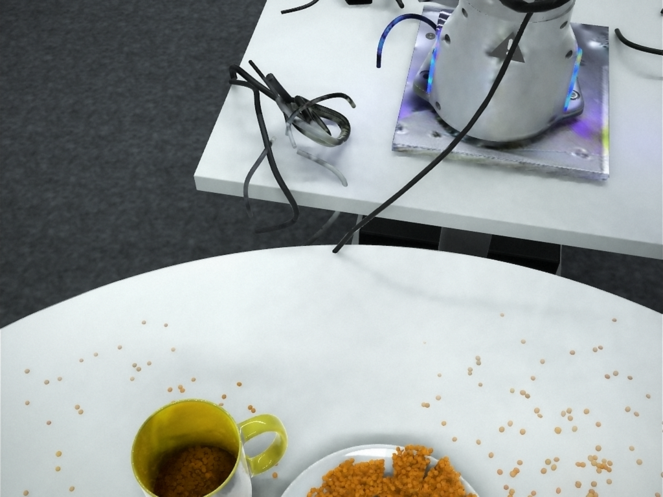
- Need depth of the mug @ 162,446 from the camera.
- 25.2 inches
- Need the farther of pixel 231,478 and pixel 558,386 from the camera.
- pixel 558,386
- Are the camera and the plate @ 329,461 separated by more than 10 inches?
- yes
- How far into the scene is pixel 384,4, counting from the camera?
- 40.6 inches
